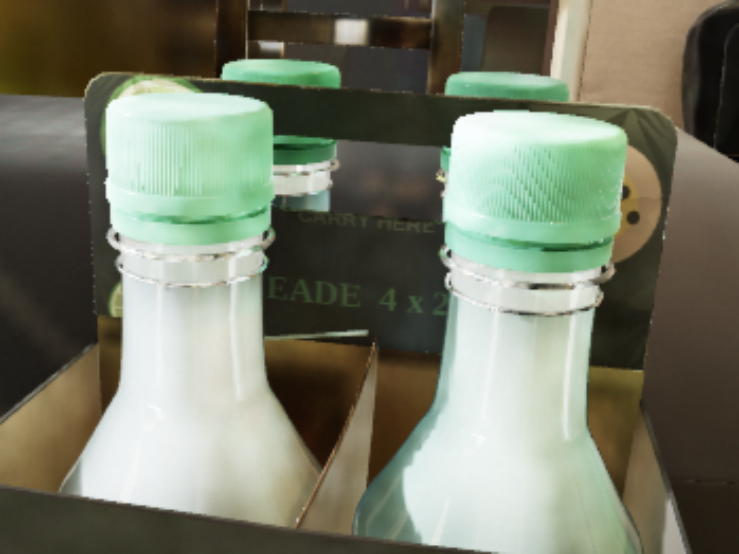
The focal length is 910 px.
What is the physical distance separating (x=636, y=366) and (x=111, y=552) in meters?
0.098

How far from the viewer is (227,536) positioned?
0.129m

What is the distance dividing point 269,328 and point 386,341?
0.023 m

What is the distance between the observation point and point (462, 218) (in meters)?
0.131

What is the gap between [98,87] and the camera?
16.9 centimetres

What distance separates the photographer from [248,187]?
13.4 centimetres

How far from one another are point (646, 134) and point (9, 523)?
4.71 inches

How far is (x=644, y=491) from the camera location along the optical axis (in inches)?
6.26

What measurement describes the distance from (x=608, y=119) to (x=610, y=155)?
0.033 metres

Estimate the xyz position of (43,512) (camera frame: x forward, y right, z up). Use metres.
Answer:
(0.133, -0.048, -0.035)

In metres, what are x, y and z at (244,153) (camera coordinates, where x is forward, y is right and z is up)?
(0.132, -0.018, 0.018)

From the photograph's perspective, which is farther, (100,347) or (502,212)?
(100,347)

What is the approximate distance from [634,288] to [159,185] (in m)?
0.087

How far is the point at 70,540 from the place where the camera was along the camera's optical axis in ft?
0.439

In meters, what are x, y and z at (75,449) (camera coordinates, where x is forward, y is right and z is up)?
(0.180, -0.059, -0.034)

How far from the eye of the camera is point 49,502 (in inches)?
5.21

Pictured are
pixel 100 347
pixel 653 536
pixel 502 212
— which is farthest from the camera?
pixel 100 347

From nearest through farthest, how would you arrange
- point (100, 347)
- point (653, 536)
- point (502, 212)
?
point (502, 212) < point (653, 536) < point (100, 347)

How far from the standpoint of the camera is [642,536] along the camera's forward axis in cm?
15.7

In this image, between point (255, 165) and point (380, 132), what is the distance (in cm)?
3.5

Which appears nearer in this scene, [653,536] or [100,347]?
[653,536]

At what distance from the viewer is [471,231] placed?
132 mm
